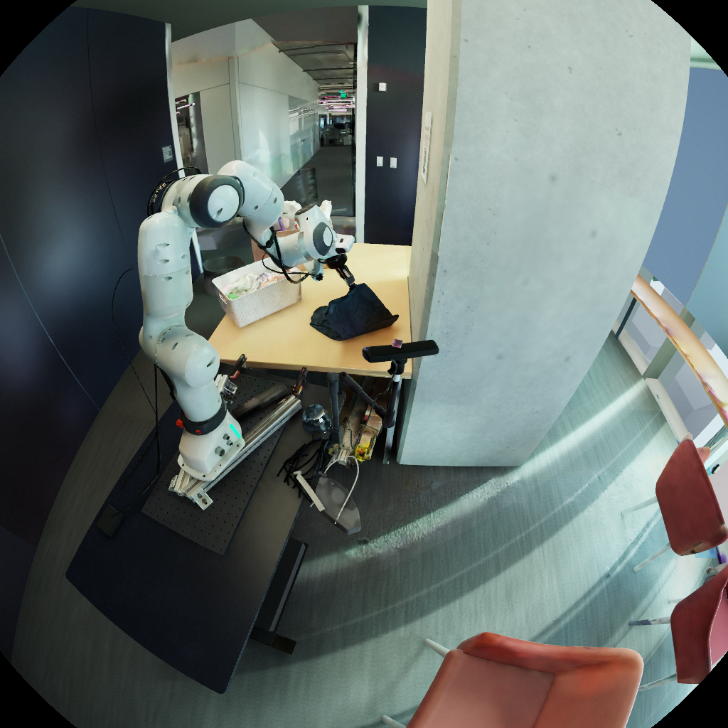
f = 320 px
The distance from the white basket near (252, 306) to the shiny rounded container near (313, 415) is 27.6 inches.
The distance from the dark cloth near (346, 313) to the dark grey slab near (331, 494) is 26.4 inches.
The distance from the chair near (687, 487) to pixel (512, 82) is 68.7 inches.
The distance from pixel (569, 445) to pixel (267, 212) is 84.2 inches.
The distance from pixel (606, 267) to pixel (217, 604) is 59.0 inches.
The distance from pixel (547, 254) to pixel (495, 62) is 23.0 inches.
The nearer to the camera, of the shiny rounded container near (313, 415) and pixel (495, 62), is pixel (495, 62).
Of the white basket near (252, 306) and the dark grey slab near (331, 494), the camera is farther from the white basket.
